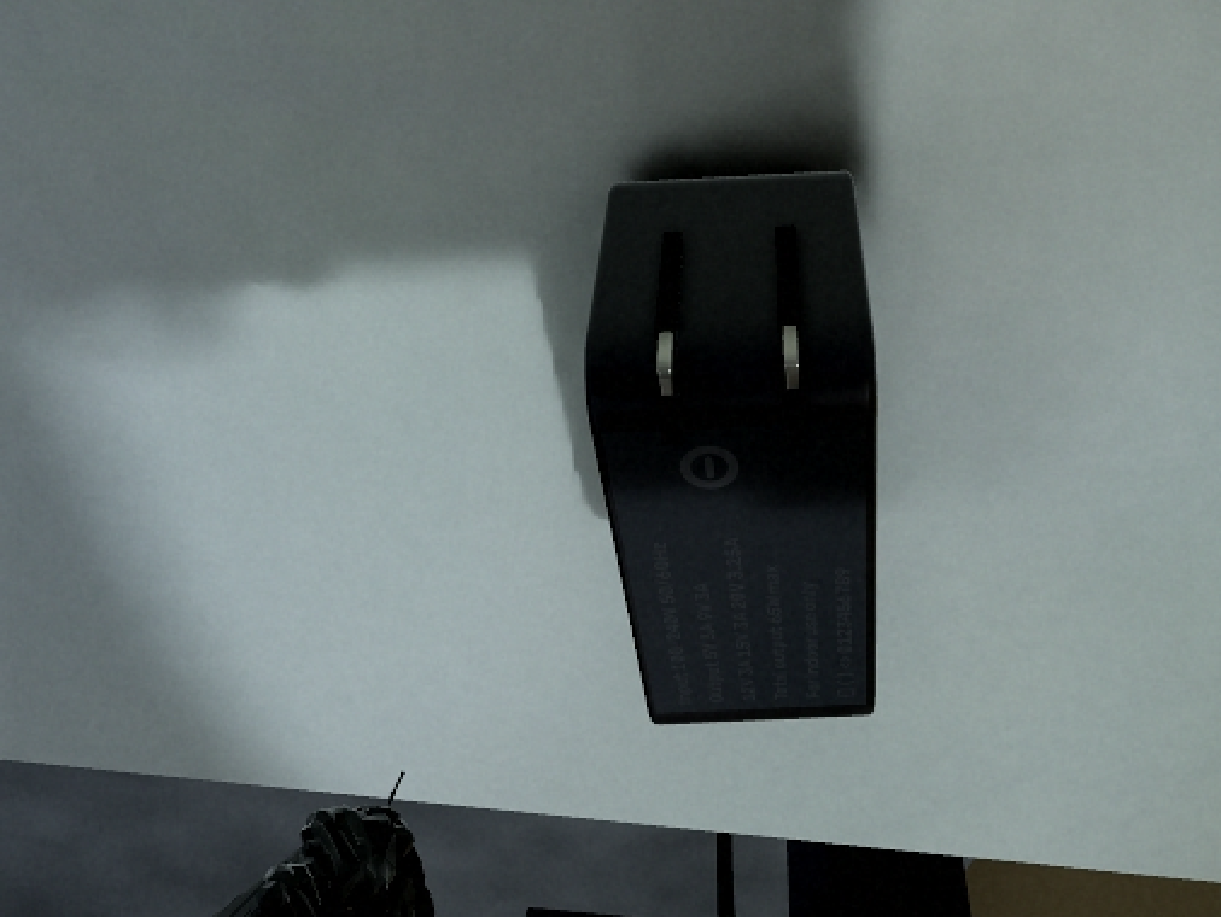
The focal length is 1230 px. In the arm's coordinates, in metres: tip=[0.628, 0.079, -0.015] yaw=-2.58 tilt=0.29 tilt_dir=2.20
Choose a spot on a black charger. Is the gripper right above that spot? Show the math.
Black charger: pixel (734, 505)
Where the gripper would land: (791, 460)
Gap right in the image ≈ -0.006 m
Gap up in the image ≈ -0.007 m
Image right, in the arm's axes = (cos(yaw), sin(yaw)) = (cos(-2.58), sin(-2.58)) = (-0.846, -0.533)
Image up, in the arm's axes = (-sin(yaw), cos(yaw)) = (0.533, -0.846)
Move = gap right * image right + gap up * image up = -0.006 * (-0.846, -0.533) + (-0.007) * (0.533, -0.846) = (0.001, 0.009) m
Target = tip + move = (0.628, 0.079) + (0.001, 0.009) = (0.629, 0.088) m
Distance to move = sqrt(0.001^2 + 0.009^2) = 0.009 m
Lined up (within 0.02 m)? 0.009 < 0.02, so yes
